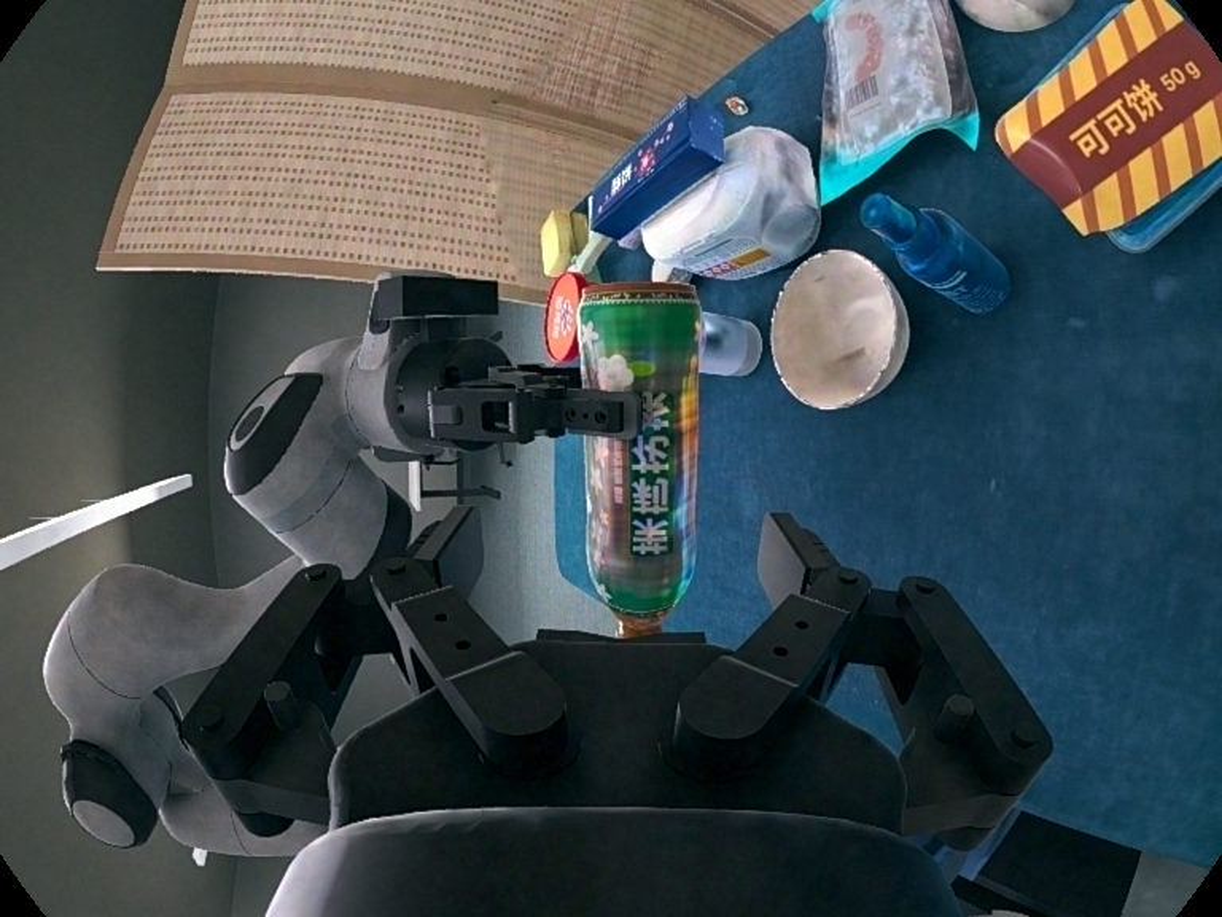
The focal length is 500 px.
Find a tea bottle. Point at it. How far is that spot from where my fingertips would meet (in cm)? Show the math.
Where the fingertips would meet: pixel (621, 531), depth ≈ 15.4 cm
Tea bottle: pixel (640, 476), depth ≈ 24.4 cm
Ahead = object depth - fingertip depth = 24.4 - 15.4 = 9.0 cm
Right of the fingertips ≈ 1.1 cm
Down from the fingertips ≈ -1.4 cm
Straight-line distance = √(ahead² + right² + down²) = √(9.0² + 1.1² + (-1.4)²) = 9.2 cm
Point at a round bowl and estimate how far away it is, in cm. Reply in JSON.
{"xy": [842, 343], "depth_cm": 37.2}
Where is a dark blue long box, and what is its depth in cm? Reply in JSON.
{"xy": [626, 185], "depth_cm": 37.9}
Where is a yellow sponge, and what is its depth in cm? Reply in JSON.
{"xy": [552, 245], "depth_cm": 78.5}
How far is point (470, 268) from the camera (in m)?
0.89
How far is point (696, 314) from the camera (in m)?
0.23
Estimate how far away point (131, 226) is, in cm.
54.6
